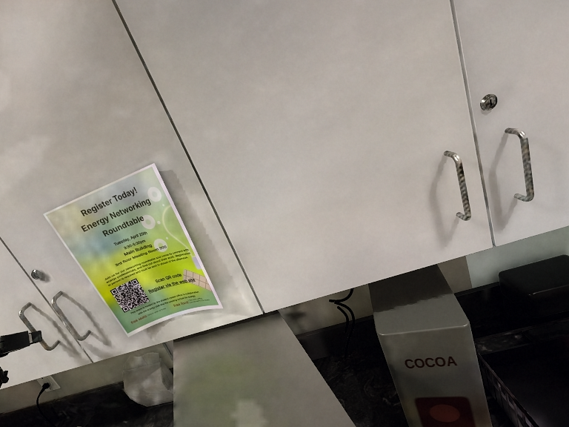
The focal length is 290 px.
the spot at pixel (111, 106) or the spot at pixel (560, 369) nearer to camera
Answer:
The spot at pixel (111, 106).
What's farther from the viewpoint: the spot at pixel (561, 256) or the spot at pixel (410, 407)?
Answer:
The spot at pixel (561, 256).
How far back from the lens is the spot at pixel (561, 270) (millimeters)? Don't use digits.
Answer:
Eight hundred eight millimetres.
